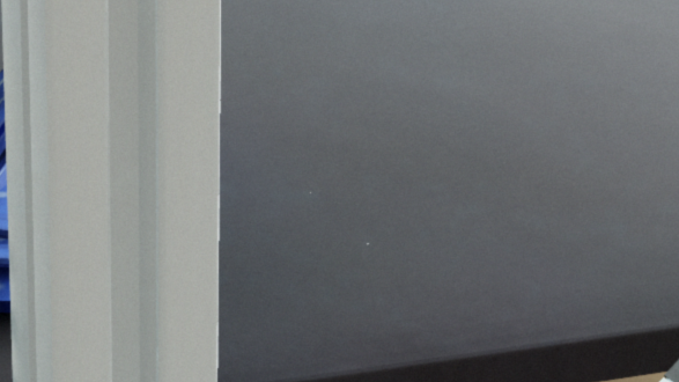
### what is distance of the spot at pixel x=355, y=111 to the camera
1.30 metres

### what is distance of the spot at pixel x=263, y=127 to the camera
1.27 metres

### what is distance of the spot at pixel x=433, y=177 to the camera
1.21 metres

